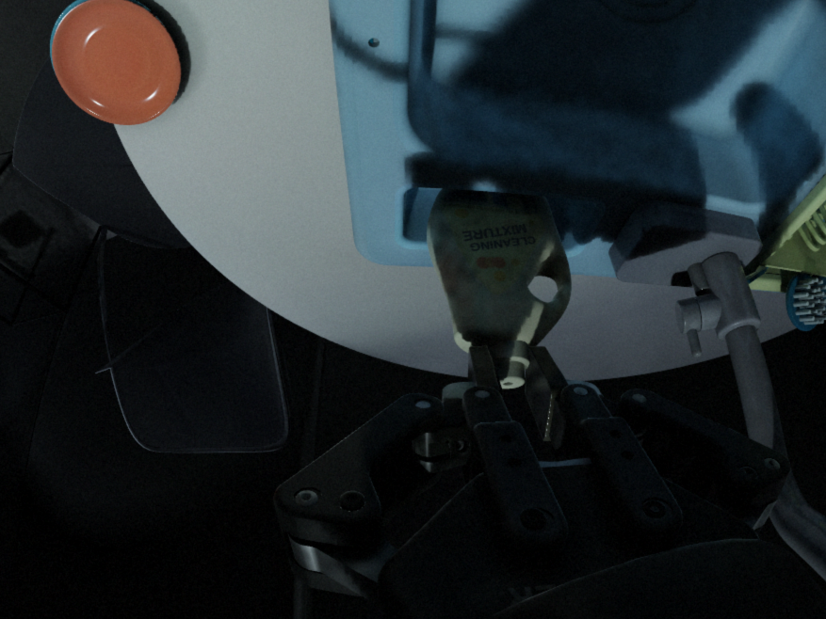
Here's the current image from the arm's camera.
side offset from the fingertips to the blue toy utensil near [801, 315] (cm; use signs: + is right): 22.1
jaw alignment to the orange toy plate near [105, 61] (cm; positive means right and up): -23.2, 16.6
the yellow green dish rack near [805, 249] relative offset (hand frame) (cm; count right and up and forward as positive): 23.7, 5.0, 7.0
remaining stroke from fingertips to the orange toy plate near [105, 61] (cm): 7.1
the blue toy utensil near [801, 315] distance along gripper axis (cm): 4.8
